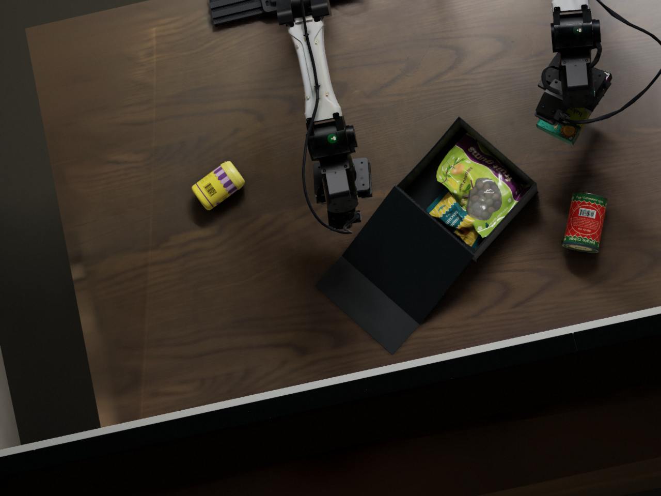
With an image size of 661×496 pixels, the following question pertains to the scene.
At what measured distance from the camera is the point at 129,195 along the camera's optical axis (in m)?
4.605

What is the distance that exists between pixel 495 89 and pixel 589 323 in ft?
2.144

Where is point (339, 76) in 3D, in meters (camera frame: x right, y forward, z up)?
(0.018, 4.597, 0.334)

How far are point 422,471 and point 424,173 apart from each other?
70.2 centimetres

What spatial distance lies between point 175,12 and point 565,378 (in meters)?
1.334

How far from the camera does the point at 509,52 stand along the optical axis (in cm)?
456.8

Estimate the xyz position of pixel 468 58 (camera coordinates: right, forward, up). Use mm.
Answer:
(267, 4575, 366)

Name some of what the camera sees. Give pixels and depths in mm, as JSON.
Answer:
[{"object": "yellow cylindrical container", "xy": [209, 194], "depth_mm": 4531}, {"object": "yellow snack packet", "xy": [458, 219], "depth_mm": 4496}, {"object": "red tin can", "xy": [582, 232], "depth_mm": 4432}, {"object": "black container box", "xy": [378, 260], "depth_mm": 4511}]

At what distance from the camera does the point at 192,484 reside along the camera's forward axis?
412.2 centimetres

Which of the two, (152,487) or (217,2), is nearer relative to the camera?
(152,487)

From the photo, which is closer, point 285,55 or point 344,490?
point 344,490

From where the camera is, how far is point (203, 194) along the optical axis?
178.37 inches

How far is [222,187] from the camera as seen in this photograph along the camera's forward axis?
178.42 inches

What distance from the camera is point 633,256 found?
4482 millimetres

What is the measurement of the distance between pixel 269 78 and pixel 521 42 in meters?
0.494

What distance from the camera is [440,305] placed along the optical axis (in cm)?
450.8

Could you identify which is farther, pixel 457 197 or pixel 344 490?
pixel 457 197

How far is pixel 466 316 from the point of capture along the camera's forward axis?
14.760 feet
